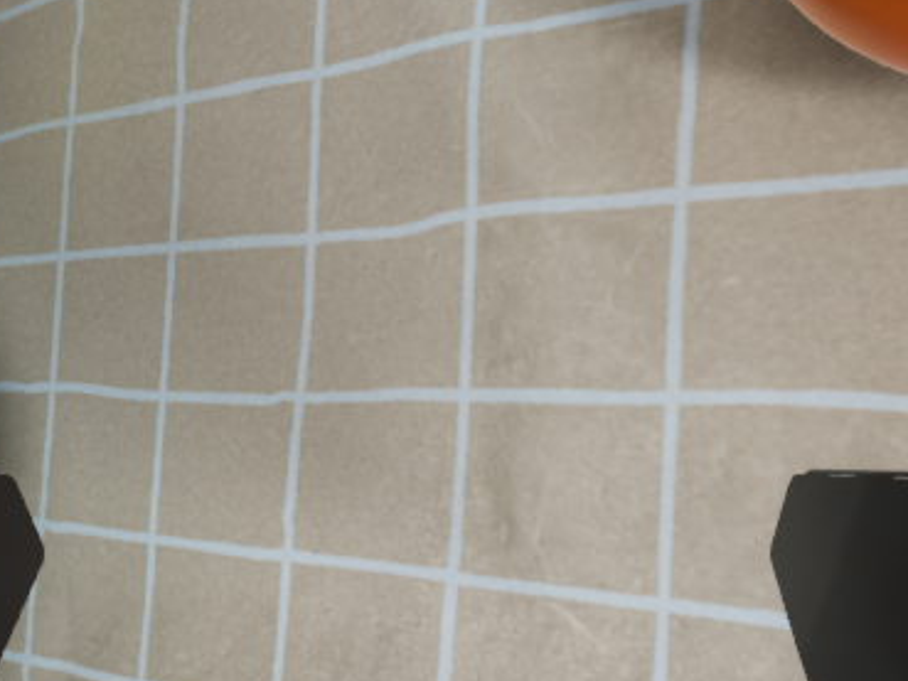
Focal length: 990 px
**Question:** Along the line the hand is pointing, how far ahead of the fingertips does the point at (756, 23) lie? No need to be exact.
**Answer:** ~12 cm

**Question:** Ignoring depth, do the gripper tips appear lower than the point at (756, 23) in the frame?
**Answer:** Yes

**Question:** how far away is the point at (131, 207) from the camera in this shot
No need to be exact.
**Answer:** ~27 cm

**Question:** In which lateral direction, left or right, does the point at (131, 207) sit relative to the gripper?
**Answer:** Left

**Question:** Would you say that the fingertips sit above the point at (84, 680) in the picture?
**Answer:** Yes

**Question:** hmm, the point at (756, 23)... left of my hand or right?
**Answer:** Right

